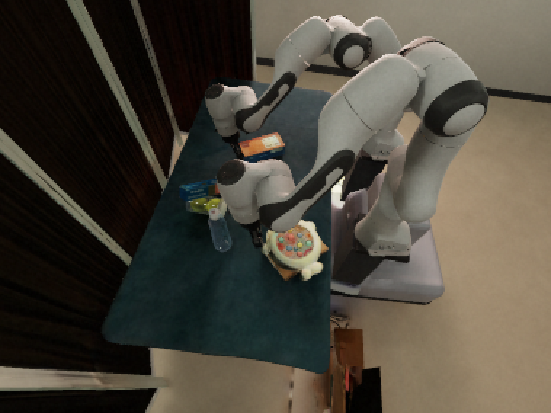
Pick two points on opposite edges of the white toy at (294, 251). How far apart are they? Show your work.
Actual span ≈ 18.5 cm
Edge pixels: (271, 259), (320, 244)
Span in pixels = √((320 - 271)² + (259 - 244)²) = 51 px
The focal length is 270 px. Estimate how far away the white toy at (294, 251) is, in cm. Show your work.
Depth = focal length · actual span / span in pixels = 270 · 18.5 / 51 = 97.9 cm
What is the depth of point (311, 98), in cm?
154.8
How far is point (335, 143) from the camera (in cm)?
51.5
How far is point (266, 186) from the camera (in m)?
0.616
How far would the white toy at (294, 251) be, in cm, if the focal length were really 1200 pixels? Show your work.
Depth = focal length · actual span / span in pixels = 1200 · 18.5 / 51 = 435.3 cm
